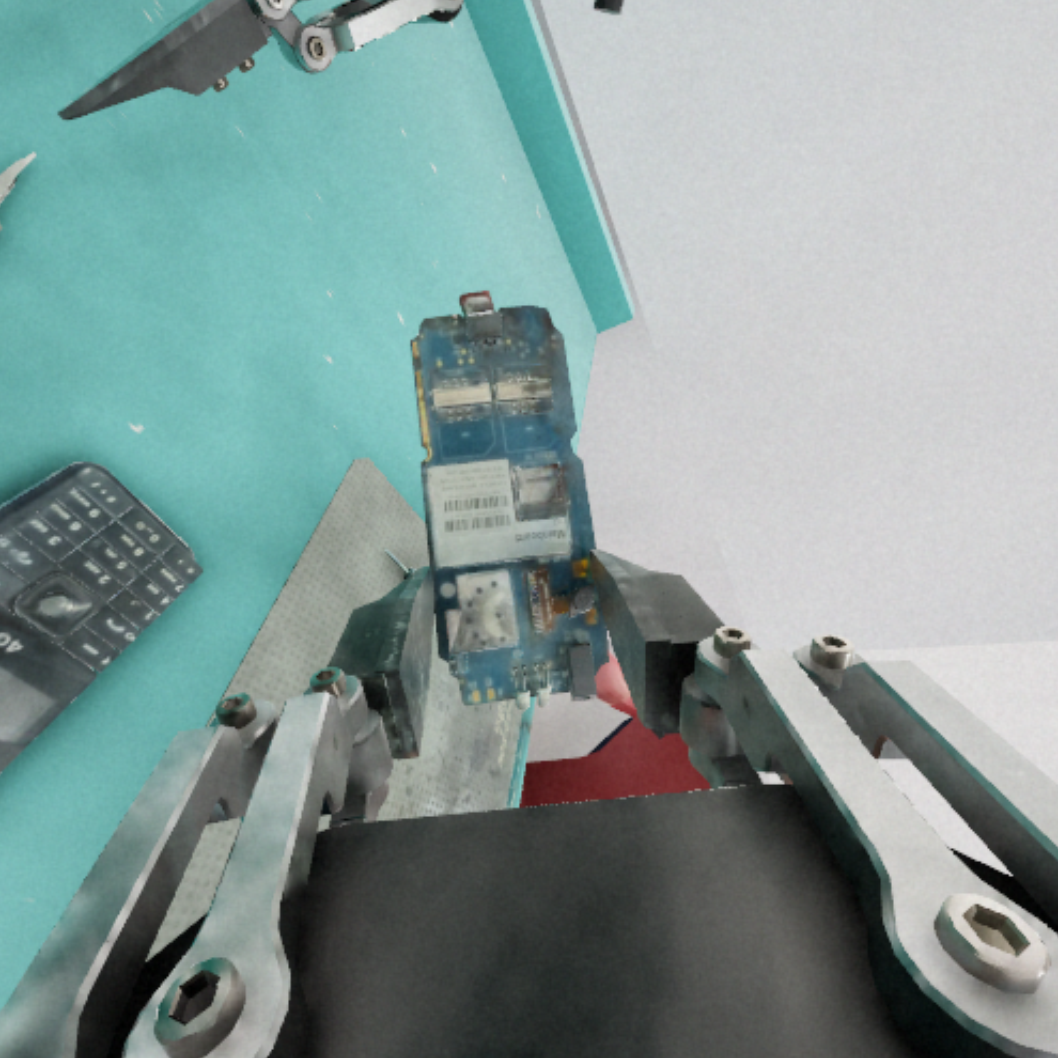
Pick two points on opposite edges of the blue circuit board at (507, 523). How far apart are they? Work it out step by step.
Actual size ≈ 12.2 cm
Edge pixels: (476, 290), (530, 697)
Size in the image = √((530 − 476)² + (697 − 290)²) = 411 px
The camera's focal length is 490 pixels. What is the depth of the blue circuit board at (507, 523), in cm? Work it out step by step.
Distance from the camera = focal length × actual size / size in the image = 490 × 12.2 / 411 = 14.5 cm
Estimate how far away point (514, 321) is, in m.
0.150
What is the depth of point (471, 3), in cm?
56.8
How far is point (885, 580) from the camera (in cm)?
123.5
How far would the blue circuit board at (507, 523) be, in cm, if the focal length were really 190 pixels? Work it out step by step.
Distance from the camera = focal length × actual size / size in the image = 190 × 12.2 / 411 = 5.6 cm
